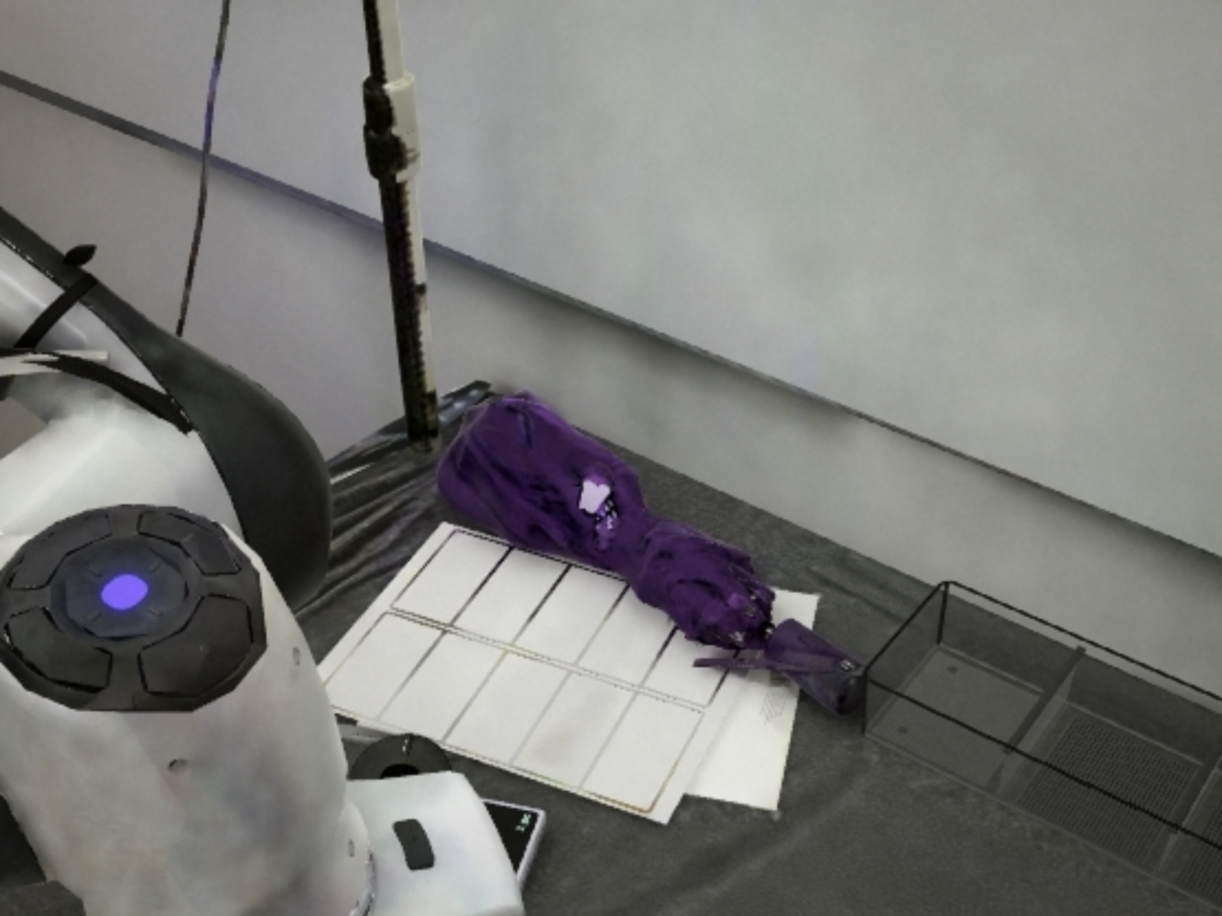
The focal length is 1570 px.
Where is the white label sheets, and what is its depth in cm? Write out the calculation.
Pixel: (520, 701)
Edges: (368, 607), (719, 726)
Apparent size = √((719 - 368)² + (726 - 607)²) = 371 px
True size ≈ 27.9 cm
Distance = focal length · true size / apparent size = 1570 · 27.9 / 371 = 118.1 cm
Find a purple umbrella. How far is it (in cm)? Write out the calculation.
Pixel: (531, 476)
Edges: (460, 426), (850, 713)
Apparent size = √((850 - 460)² + (713 - 426)²) = 484 px
True size ≈ 37.0 cm
Distance = focal length · true size / apparent size = 1570 · 37.0 / 484 = 120.0 cm
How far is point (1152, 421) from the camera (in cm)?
103.4
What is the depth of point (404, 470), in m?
1.308
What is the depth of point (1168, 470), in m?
1.045
